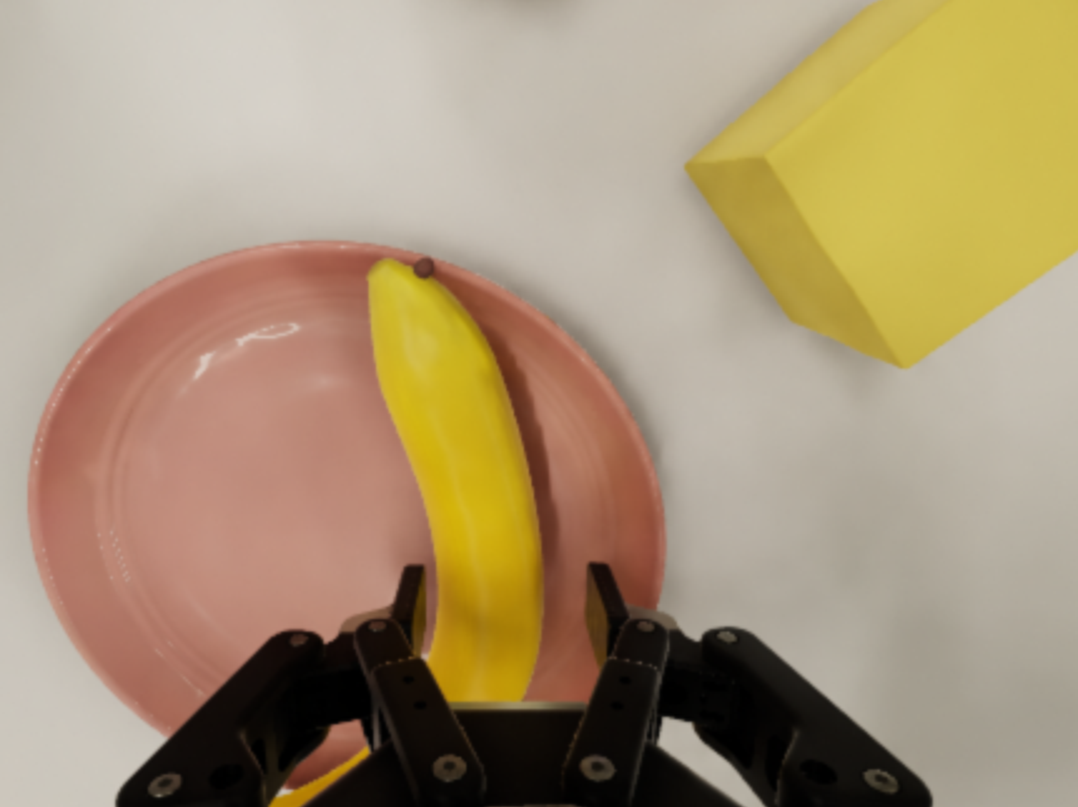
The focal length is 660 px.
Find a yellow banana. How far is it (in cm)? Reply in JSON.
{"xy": [495, 607], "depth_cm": 19.9}
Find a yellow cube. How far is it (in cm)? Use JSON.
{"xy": [958, 186], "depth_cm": 13.5}
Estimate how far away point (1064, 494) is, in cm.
22.8
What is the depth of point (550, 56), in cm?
17.9
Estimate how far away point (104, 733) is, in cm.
27.0
